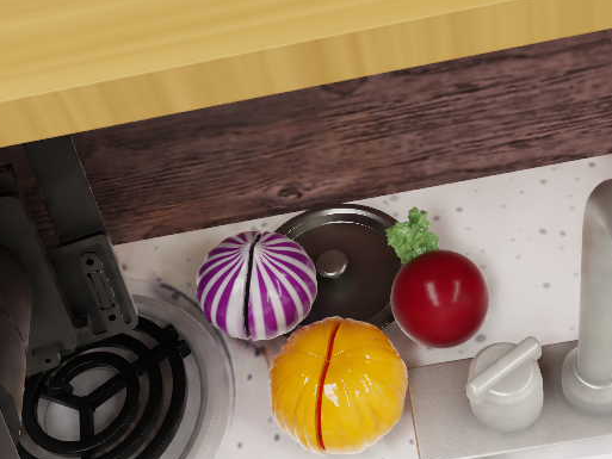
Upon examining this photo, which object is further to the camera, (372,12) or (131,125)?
(131,125)

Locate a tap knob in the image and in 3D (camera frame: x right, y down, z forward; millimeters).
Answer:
(507,385), at (84, 65, 416)

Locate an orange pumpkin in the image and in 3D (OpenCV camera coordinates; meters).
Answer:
(353, 398), at (0.020, 0.073, 0.428)

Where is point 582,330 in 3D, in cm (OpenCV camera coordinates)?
(11.0, 4.0, 39.6)

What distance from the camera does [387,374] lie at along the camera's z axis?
43.6 centimetres

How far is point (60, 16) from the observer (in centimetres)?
23.6

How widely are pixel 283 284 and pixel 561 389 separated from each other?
0.443 ft

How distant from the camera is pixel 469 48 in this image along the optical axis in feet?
0.72

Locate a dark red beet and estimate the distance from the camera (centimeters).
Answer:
(451,291), 45.7 centimeters

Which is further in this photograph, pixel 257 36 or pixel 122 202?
pixel 122 202

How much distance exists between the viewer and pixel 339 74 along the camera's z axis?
0.731 ft

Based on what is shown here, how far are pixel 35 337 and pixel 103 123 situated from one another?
23.4cm

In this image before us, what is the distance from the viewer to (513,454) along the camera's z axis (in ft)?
1.41

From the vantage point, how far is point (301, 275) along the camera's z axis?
477 mm

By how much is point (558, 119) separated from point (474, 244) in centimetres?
7.8

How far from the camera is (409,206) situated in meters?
0.54

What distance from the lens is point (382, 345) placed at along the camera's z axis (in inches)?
17.49

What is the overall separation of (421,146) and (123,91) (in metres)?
0.32

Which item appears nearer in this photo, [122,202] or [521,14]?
[521,14]

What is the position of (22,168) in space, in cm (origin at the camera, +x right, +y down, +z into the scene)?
(-14.5, -3.1, 51.2)
